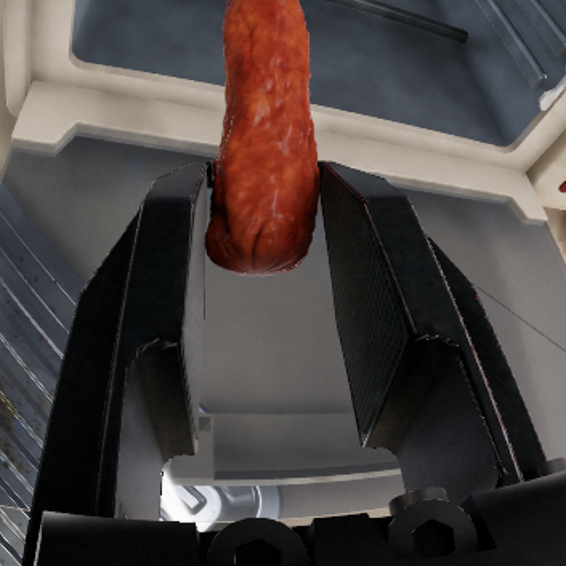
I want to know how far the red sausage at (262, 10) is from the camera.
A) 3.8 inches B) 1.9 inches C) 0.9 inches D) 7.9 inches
A) 3.8 inches
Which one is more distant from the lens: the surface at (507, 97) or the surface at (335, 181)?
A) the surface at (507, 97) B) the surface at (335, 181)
A) the surface at (507, 97)
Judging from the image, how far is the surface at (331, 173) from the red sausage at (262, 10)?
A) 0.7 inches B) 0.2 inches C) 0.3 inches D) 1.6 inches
D) 1.6 inches
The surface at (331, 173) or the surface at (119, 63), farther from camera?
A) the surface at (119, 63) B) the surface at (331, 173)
A) the surface at (119, 63)
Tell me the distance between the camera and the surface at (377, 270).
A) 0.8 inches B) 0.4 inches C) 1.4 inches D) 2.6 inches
D) 2.6 inches
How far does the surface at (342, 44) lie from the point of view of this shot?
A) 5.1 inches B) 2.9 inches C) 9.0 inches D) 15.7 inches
C) 9.0 inches
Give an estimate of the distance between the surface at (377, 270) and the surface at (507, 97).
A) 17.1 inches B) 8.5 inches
B) 8.5 inches
